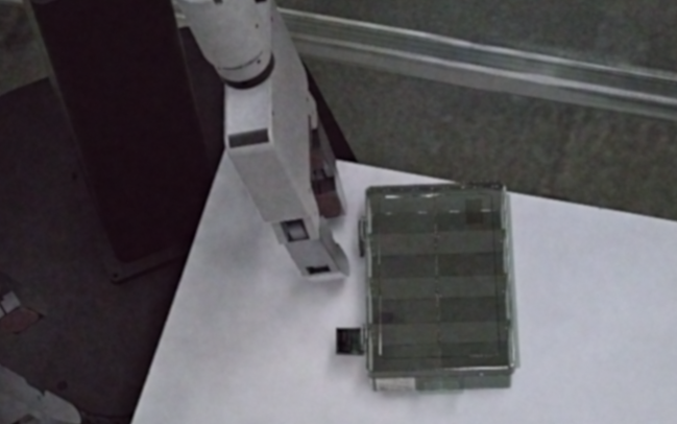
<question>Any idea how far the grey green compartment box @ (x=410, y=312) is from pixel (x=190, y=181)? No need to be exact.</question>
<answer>0.6 meters.</answer>
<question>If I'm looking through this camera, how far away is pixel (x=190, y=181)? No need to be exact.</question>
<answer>2.1 meters.</answer>
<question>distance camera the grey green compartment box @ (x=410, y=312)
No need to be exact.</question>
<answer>1.6 meters.</answer>
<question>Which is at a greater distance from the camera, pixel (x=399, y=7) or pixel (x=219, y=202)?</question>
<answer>Pixel (x=399, y=7).</answer>
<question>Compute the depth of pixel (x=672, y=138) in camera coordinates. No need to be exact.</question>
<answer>2.6 meters.</answer>
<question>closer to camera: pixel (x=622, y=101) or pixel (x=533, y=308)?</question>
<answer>Pixel (x=533, y=308).</answer>
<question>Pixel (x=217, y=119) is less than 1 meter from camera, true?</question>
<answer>No.</answer>
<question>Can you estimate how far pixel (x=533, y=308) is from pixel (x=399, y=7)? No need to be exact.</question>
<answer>1.2 meters.</answer>
